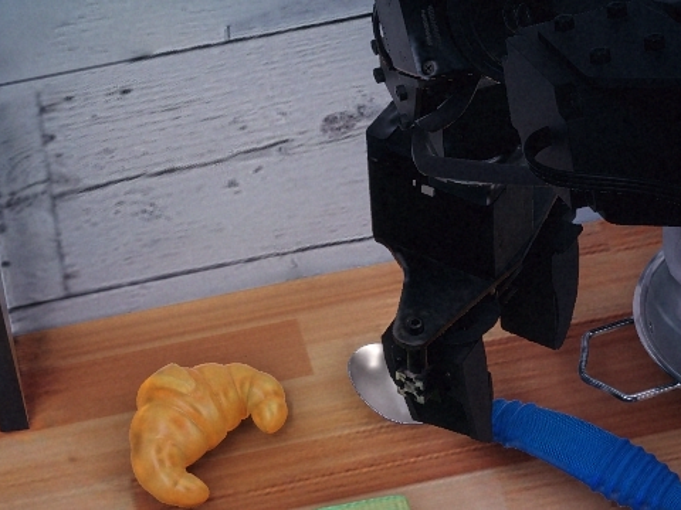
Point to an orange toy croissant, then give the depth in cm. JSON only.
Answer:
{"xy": [163, 441], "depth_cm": 105.7}

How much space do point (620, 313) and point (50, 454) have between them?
0.210 m

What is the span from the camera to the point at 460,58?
853 mm

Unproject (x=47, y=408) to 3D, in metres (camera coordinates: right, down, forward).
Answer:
(-0.103, 0.054, 1.095)

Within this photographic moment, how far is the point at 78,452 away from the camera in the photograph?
108.0 centimetres

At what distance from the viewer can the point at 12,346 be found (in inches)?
42.19

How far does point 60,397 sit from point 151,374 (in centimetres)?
3.3

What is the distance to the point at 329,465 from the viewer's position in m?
1.070

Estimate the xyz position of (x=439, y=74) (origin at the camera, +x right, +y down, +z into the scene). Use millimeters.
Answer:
(27, -50, 853)

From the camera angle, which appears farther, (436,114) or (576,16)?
(436,114)

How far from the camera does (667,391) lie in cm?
104.9

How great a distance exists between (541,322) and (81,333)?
17.8 centimetres

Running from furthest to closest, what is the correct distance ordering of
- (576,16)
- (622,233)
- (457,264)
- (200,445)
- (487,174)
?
(622,233) → (200,445) → (457,264) → (487,174) → (576,16)

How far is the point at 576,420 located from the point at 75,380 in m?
0.181

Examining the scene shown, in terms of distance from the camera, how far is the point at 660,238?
1.139 m

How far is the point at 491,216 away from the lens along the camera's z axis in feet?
3.171

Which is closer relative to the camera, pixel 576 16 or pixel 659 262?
pixel 576 16

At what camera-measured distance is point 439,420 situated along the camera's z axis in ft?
3.344
